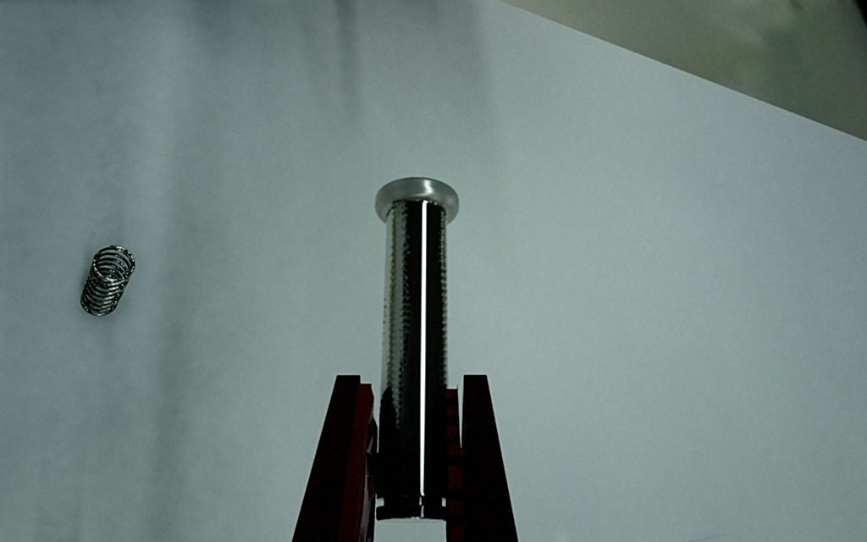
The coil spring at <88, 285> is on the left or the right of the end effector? Left
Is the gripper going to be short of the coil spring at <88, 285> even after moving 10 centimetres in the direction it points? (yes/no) Yes
